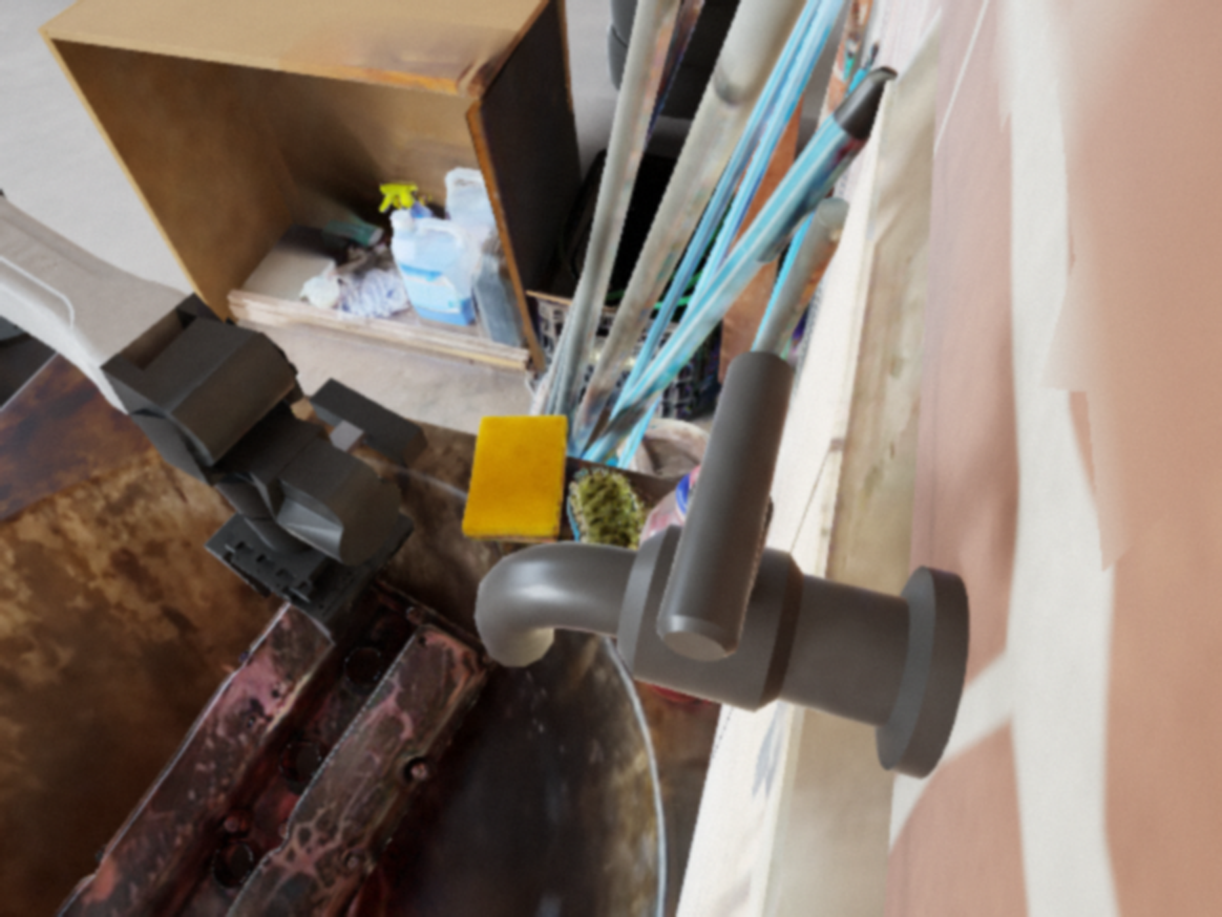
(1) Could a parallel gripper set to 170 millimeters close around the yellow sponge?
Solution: Yes.
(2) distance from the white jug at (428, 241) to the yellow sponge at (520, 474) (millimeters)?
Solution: 1265 millimeters.
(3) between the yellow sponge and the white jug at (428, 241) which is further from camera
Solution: The white jug.
